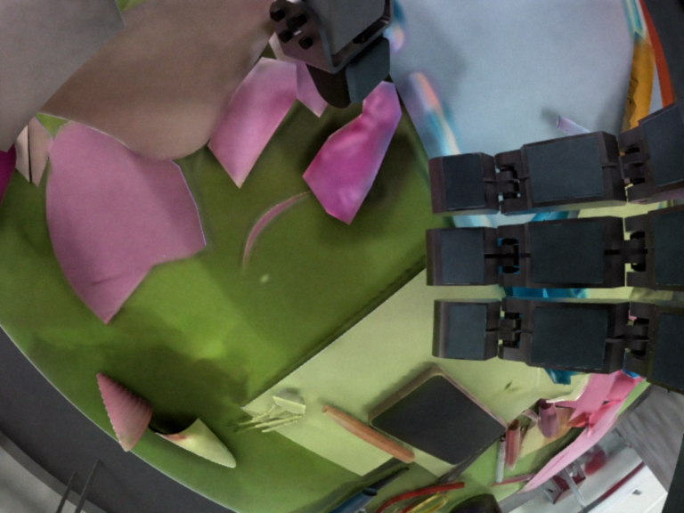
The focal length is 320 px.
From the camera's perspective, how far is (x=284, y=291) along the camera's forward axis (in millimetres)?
197

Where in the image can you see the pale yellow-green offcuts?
(289,402)

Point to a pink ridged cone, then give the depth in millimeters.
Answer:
[134, 411], 200 millimeters

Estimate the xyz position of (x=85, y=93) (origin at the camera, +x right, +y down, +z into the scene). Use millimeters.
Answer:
(-100, -63, 85)

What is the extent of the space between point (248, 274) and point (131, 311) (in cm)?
9.5

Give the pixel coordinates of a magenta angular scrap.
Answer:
[357, 147]

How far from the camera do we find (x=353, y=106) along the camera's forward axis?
6.39 inches

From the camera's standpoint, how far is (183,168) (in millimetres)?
163

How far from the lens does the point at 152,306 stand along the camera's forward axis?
0.628ft

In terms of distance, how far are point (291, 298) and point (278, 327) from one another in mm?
24

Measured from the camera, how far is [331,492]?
0.962ft

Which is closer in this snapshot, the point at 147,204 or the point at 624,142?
the point at 624,142

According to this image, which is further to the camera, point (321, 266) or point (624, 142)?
point (321, 266)

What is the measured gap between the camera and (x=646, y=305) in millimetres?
77

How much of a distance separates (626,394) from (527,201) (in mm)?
363

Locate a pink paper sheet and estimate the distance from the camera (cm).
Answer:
(137,213), 16.7 cm

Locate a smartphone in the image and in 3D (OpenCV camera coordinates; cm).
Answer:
(456,434), at (10.5, 16.3, 25.1)

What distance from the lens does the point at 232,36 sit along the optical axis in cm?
11.6

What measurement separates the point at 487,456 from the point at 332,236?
329mm

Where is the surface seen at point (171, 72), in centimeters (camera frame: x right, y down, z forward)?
(-7.5, -8.0, 11.1)

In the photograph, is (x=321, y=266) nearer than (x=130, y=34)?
No

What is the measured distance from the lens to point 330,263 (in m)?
0.194
